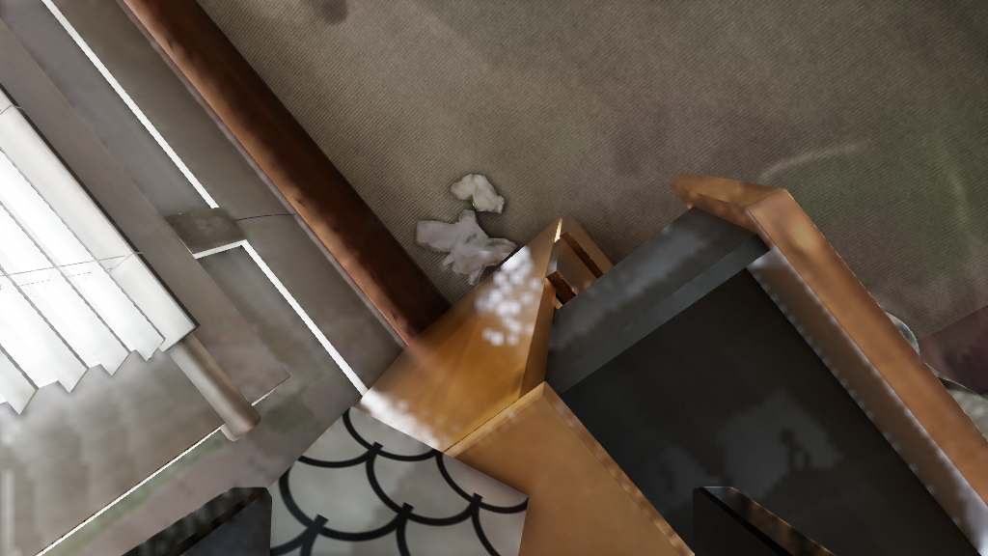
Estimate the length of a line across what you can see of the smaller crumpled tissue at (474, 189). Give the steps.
Real size ~ 10.9 cm
Edges: (459, 179), (502, 207)
Apparent size = sqrt((502 - 459)**2 + (207 - 179)**2) = 51 px
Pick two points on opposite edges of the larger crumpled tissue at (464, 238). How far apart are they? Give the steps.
Real size ~ 12.0 cm
Edges: (444, 265), (477, 221)
Apparent size = sqrt((477 - 444)**2 + (265 - 221)**2) = 55 px
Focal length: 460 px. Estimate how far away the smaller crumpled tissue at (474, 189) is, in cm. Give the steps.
Distance from the camera = focal length * real size / apparent size = 460 * 10.9 / 51 = 98.3 cm
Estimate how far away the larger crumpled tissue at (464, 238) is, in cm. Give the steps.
Distance from the camera = focal length * real size / apparent size = 460 * 12.0 / 55 = 100.4 cm
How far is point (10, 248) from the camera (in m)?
0.51
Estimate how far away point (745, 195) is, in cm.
25.6
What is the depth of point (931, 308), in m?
0.90
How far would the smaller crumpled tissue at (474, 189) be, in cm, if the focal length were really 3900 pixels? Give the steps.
Distance from the camera = focal length * real size / apparent size = 3900 * 10.9 / 51 = 833.5 cm
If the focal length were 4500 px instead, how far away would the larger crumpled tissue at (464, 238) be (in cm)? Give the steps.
Distance from the camera = focal length * real size / apparent size = 4500 * 12.0 / 55 = 981.8 cm
